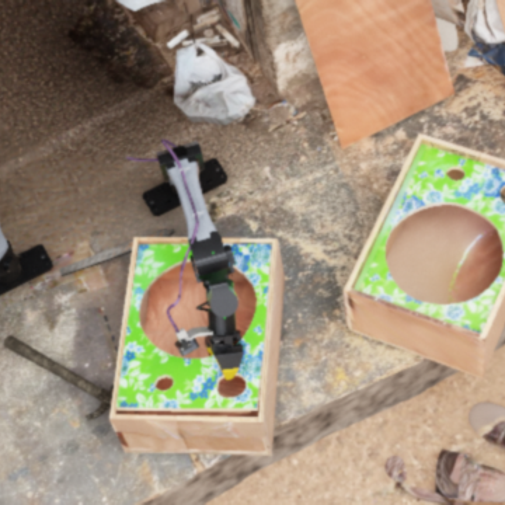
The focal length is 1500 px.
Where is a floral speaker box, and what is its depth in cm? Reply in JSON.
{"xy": [422, 264], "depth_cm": 339.5}
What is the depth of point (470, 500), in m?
3.348
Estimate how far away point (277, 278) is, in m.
3.257
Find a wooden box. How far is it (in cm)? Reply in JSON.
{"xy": [208, 438], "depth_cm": 315.3}
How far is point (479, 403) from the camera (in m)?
3.464
